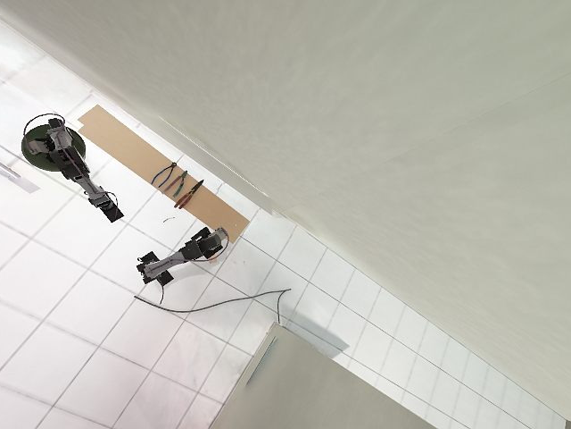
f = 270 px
What's the distance from my viewpoint to the long pale strip near (11, 175)? (Unit: feet)
=> 4.8 ft
What's the depth to the spot at (105, 122)? (Unit: feet)
=> 5.5 ft
When you look at this picture and think about how far things are from the camera, which would you say is nearer, the spot at (122, 214) or the spot at (173, 263)?
=> The spot at (173, 263)
